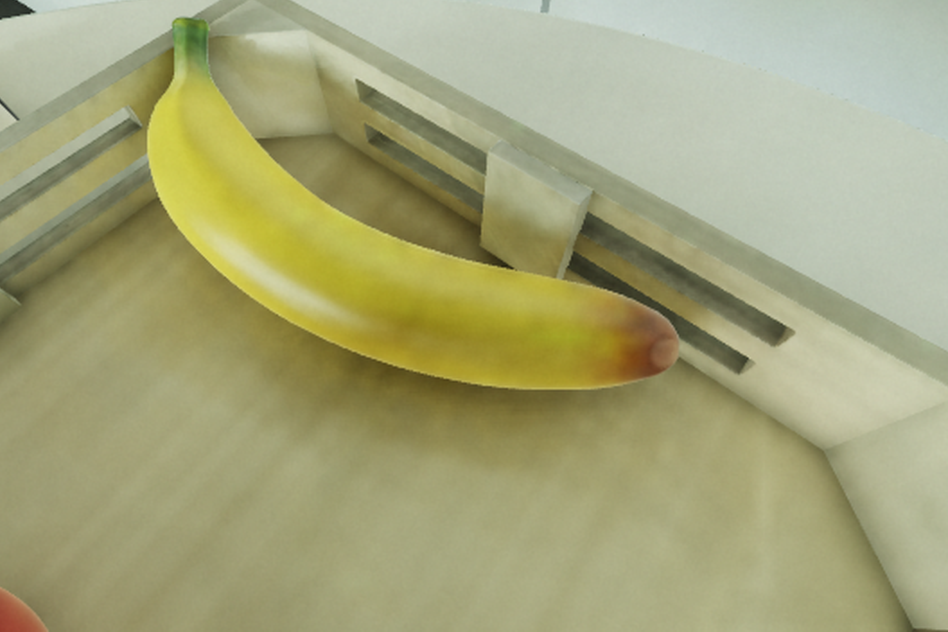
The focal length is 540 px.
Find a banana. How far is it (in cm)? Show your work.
Position in the image: (340, 279)
Opposite edges: (154, 111), (585, 389)
Apparent span = √((585 − 154)² + (389 − 111)²) = 513 px
Physical span ≈ 15.1 cm
Distance = focal length × physical span ÷ apparent span = 540 × 15.1 ÷ 513 = 15.9 cm
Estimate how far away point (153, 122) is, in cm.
17.3
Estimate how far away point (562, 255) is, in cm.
16.4
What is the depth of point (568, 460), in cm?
15.5
